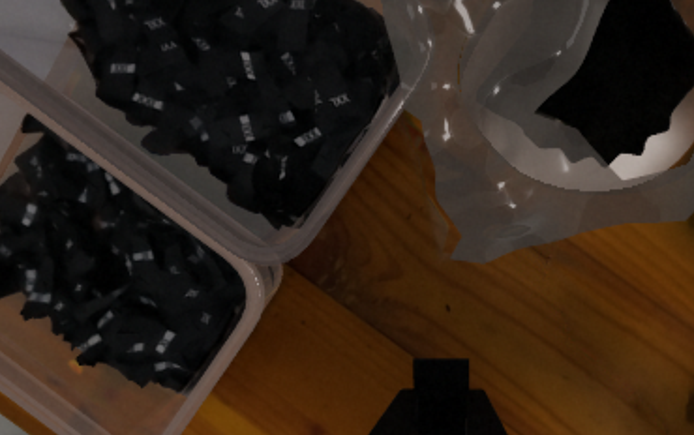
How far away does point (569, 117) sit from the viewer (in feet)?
0.55

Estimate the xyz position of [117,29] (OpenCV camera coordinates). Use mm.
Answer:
(-96, -87, 242)

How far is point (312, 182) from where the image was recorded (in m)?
0.20

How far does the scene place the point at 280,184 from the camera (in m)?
0.21

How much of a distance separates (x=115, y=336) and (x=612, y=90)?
264mm

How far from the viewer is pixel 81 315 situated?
0.28 meters

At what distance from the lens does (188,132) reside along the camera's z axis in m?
0.24

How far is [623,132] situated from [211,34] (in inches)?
7.21

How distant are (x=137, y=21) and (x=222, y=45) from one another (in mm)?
40

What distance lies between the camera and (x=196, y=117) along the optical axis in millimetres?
234

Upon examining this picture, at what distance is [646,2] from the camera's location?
0.520 feet

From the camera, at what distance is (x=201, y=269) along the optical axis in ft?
0.82

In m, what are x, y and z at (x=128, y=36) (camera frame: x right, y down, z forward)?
(-0.091, -0.083, 0.241)

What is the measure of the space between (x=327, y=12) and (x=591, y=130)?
0.12 metres

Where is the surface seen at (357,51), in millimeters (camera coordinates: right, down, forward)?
(8, -70, 197)

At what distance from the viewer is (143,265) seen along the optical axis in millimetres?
263
